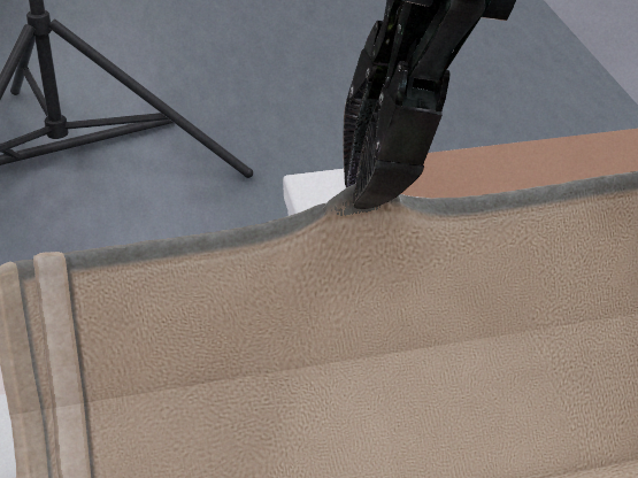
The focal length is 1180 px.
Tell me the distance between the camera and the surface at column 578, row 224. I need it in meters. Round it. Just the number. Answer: 0.7
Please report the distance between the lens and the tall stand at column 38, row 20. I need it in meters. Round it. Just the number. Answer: 2.2
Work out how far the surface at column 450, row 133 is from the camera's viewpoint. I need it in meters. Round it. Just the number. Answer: 2.6
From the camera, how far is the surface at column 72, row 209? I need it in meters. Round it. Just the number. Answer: 2.4
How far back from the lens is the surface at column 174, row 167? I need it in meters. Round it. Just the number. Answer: 2.5
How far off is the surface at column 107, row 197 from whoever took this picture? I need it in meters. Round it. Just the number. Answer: 2.4
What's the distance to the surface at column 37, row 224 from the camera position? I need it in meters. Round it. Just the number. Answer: 2.3
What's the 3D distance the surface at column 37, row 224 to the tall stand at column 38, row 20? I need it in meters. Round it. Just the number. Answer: 0.4
